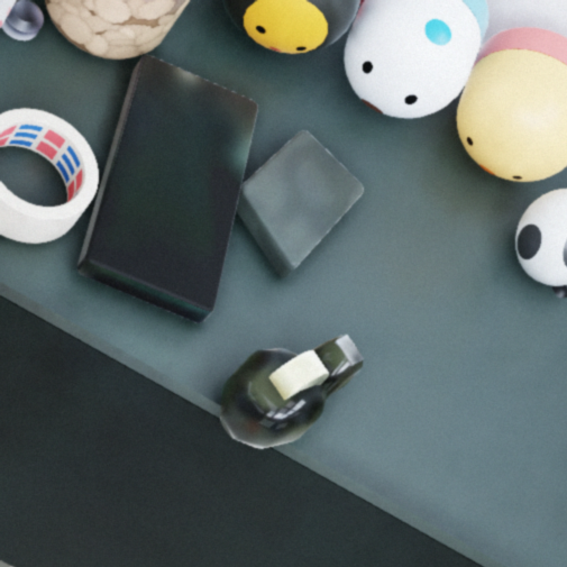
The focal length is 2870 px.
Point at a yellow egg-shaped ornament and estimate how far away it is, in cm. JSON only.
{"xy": [515, 139], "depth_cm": 224.2}
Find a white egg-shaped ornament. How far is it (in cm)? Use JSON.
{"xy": [412, 46], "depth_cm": 220.4}
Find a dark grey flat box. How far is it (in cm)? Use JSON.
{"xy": [298, 213], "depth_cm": 217.6}
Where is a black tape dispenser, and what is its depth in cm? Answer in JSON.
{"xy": [273, 410], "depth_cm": 205.6}
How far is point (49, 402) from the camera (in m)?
2.158
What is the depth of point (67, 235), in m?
2.102
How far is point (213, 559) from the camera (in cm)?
225.8
